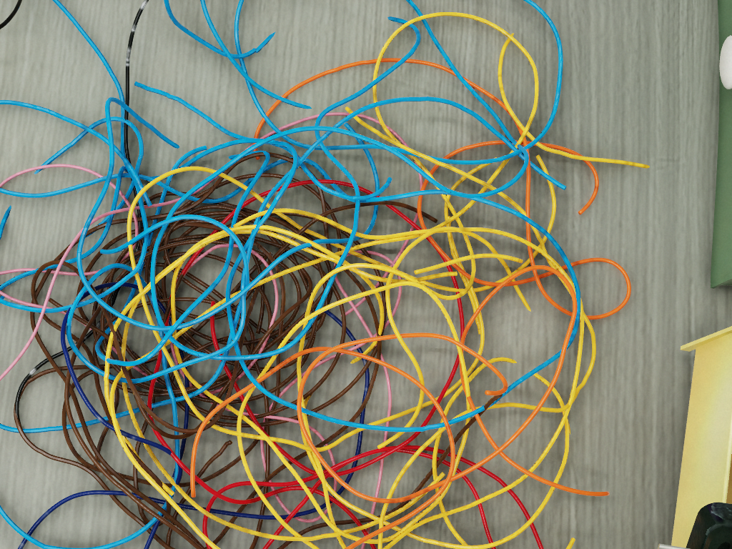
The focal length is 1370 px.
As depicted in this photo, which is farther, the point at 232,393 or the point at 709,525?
the point at 232,393

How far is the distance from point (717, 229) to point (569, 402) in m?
0.106

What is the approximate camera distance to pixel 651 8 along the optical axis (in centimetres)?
63.5

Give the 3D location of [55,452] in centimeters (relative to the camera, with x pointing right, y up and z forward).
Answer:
(-13.0, -7.5, 57.6)

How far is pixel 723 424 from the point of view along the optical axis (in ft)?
1.703

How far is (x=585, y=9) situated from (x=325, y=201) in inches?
6.01

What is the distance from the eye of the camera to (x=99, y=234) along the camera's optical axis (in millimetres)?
594

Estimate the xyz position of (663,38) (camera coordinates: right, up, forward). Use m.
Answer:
(0.137, 0.109, 0.633)

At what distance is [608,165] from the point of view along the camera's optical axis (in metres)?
0.619

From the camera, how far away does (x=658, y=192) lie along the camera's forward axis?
0.619 metres

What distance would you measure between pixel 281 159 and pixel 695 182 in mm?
188

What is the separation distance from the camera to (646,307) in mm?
609

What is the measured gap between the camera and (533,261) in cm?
59.4

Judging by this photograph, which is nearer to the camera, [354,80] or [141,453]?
[141,453]

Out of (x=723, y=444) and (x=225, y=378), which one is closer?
(x=723, y=444)

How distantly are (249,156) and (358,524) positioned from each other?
0.539ft

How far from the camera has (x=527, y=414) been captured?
59.5 cm
